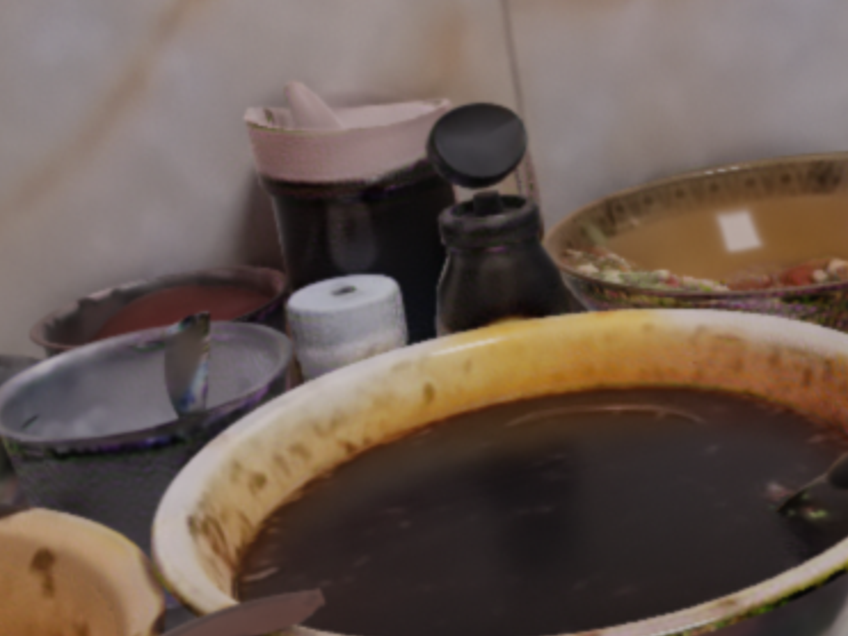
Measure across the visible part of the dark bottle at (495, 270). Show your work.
Physical size ≈ 5.0 cm
Edges: (481, 192), (505, 323)
Size in the image = √((505 - 481)² + (323 - 192)²) = 133 px
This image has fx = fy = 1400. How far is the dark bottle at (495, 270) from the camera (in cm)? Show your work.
Depth = focal length × physical size / size in the image = 1400 × 5.0 / 133 = 52.6 cm
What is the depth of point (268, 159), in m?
0.574
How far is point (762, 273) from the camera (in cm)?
68.4
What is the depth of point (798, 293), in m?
0.504
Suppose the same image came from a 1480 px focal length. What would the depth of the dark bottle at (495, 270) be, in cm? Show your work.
Depth = focal length × physical size / size in the image = 1480 × 5.0 / 133 = 55.6 cm
